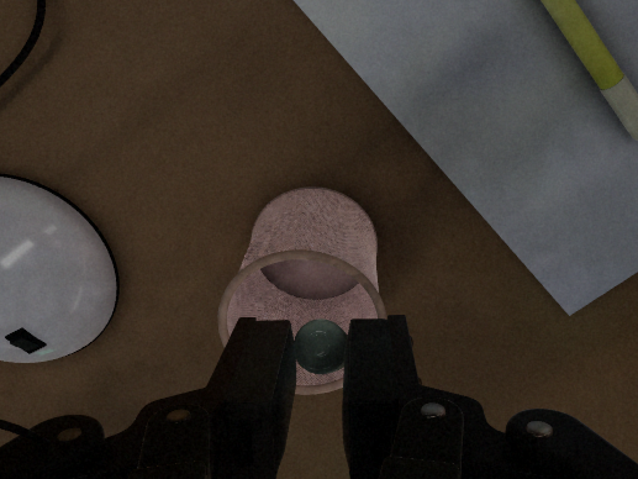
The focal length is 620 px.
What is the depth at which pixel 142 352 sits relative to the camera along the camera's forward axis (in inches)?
18.00

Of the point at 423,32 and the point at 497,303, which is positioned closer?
the point at 423,32

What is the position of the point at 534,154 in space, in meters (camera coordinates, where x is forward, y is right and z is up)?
(0.372, 0.132, 0.052)

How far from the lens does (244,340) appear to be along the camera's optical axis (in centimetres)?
16.2

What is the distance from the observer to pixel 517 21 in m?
0.339

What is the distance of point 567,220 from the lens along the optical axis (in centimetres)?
38.9

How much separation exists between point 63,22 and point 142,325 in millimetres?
207

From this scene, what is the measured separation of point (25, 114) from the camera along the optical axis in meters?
0.383

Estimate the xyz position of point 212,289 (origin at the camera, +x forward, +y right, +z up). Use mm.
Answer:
(431, -73, -34)

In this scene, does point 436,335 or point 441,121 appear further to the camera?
point 436,335

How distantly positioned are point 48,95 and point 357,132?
188mm

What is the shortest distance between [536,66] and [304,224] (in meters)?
0.162

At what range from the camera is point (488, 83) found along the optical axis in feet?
1.164

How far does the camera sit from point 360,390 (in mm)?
134

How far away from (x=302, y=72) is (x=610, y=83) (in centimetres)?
17.4

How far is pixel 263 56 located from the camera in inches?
14.13

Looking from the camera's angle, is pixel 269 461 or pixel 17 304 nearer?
pixel 269 461
